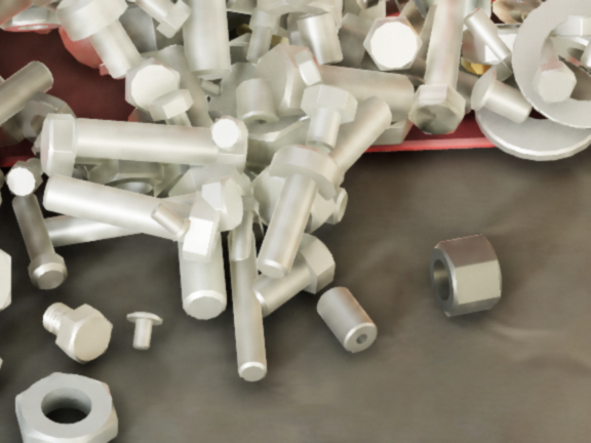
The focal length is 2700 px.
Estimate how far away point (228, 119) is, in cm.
49.9
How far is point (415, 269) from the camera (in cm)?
51.1
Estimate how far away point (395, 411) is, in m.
0.482
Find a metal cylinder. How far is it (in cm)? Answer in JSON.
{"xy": [340, 306], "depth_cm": 49.2}
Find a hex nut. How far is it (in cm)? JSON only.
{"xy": [54, 391], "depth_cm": 47.6}
